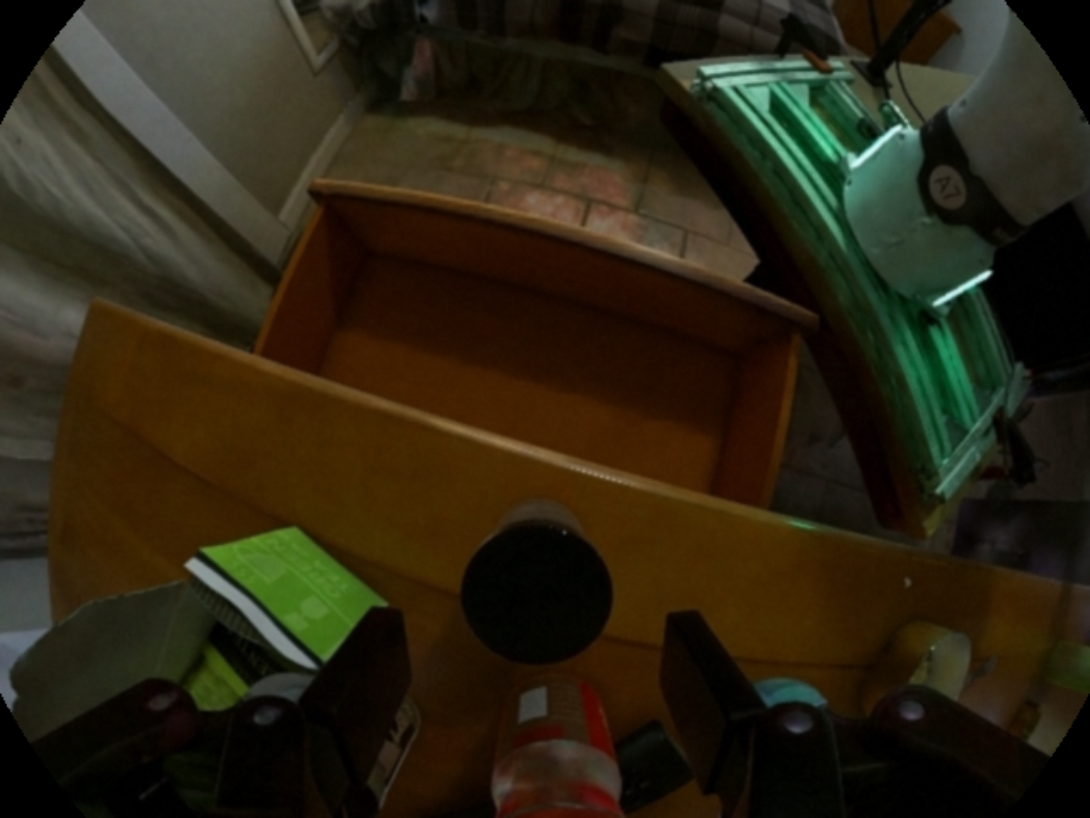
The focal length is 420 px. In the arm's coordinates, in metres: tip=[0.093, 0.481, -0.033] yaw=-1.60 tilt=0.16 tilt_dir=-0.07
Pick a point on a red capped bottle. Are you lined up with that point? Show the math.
Red capped bottle: pixel (550, 754)
Spot straight below the gripper: (535, 608)
Gap right in the picture ≈ 0.005 m
Gap up in the picture ≈ -0.070 m
Picture right, in the arm's axes = (cos(yaw), sin(yaw)) = (cos(-1.60), sin(-1.60)) = (-0.029, -1.000)
Picture up, in the arm's axes = (-sin(yaw), cos(yaw)) = (1.000, -0.029)
Move = gap right * picture right + gap up * picture up = 0.005 * (-0.029, -1.000) + (-0.070) * (1.000, -0.029) = (-0.070, -0.003) m
Target = tip + move = (0.093, 0.481) + (-0.070, -0.003) = (0.023, 0.478) m
Distance to move = sqrt((-0.070)^2 + (-0.003)^2) = 0.070 m
Lined up (within 0.02 m)? 0.070 >= 0.02, so no
